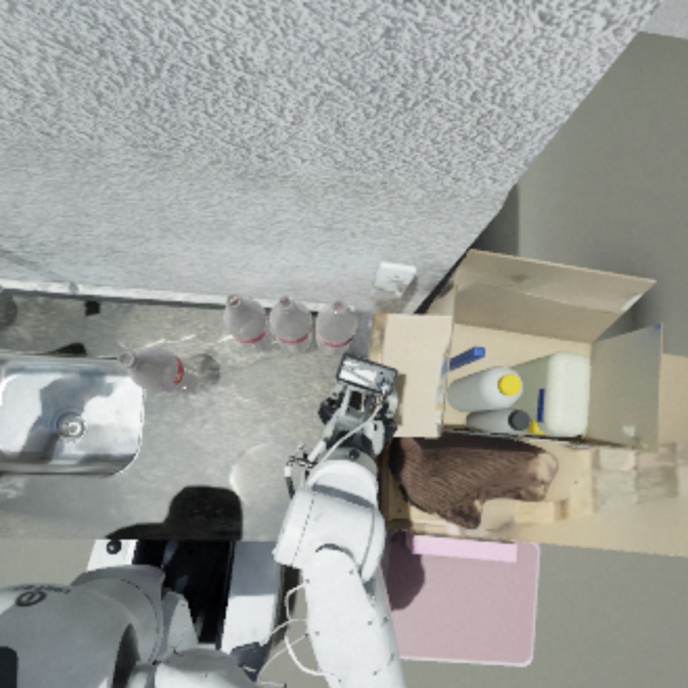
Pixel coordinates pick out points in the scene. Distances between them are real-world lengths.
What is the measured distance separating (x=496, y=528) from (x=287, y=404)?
56.0cm

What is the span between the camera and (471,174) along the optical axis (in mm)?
537

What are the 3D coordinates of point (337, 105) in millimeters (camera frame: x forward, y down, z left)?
(446, -212, -1)

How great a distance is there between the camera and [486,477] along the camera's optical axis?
101.5cm

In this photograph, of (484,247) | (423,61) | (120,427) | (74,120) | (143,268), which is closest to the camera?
(423,61)

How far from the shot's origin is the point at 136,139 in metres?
0.530

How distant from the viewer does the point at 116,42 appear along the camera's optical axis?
1.316 feet

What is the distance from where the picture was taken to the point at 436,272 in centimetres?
84.2

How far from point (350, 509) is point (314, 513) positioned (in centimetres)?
3.9

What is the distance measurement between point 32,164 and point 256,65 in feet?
1.082

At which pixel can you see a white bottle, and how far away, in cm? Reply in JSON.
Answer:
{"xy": [477, 394], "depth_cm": 86.0}

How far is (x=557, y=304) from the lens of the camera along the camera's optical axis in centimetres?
89.8

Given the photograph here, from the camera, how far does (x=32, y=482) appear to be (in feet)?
3.507

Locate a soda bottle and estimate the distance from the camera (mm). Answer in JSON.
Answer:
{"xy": [147, 371], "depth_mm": 855}

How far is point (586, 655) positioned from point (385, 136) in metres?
2.285

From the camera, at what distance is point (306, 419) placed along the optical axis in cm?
111.5

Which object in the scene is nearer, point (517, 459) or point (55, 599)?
point (55, 599)

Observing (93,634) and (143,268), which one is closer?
(93,634)

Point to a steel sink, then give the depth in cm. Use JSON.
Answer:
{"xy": [47, 427], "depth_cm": 123.9}

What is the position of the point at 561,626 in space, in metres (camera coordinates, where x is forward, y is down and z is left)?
(1.864, 1.215, -0.943)
